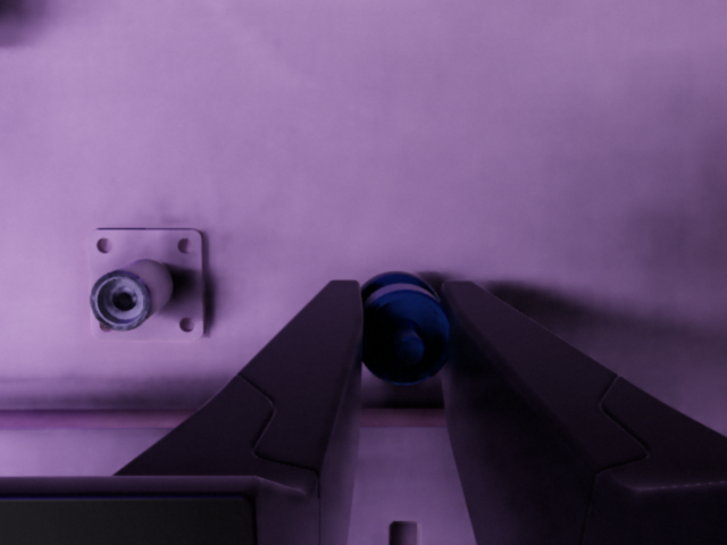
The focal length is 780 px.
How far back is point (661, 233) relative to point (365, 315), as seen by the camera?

It's 2.5 cm deeper.

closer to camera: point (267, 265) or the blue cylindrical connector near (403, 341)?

That's the blue cylindrical connector near (403, 341).

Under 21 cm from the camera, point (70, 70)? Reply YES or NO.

YES

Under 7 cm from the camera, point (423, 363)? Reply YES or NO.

NO

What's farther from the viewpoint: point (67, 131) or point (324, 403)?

Point (67, 131) is the more distant one.

